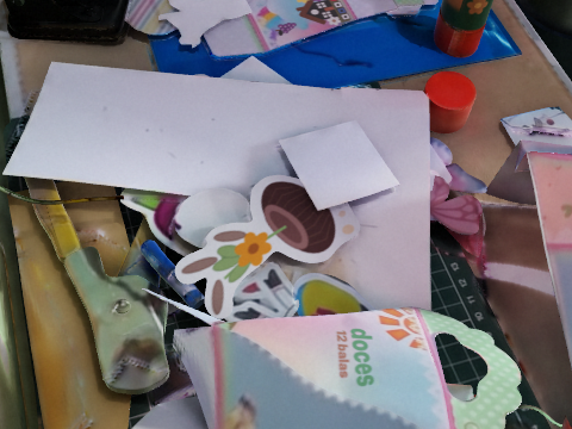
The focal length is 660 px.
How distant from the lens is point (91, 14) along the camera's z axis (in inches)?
16.67

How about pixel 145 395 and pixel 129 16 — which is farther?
pixel 129 16

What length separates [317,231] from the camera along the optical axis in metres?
0.330

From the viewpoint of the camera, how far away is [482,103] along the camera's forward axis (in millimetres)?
422

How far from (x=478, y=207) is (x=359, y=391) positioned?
0.152m

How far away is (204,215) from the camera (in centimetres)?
32.9

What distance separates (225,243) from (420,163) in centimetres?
12.0

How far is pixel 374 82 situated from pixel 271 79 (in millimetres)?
66

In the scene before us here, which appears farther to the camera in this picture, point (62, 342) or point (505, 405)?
point (62, 342)

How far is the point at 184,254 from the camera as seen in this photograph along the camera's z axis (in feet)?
1.058

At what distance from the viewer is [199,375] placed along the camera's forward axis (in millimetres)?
251

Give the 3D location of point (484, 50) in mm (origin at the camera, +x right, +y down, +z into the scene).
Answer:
(134, -111, 446)

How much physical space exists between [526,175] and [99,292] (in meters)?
0.226

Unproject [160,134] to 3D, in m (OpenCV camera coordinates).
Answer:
(-0.067, -0.043, 0.361)

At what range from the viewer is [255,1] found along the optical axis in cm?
45.2

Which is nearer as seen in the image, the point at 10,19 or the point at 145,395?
the point at 145,395

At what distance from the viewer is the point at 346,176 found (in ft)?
1.143

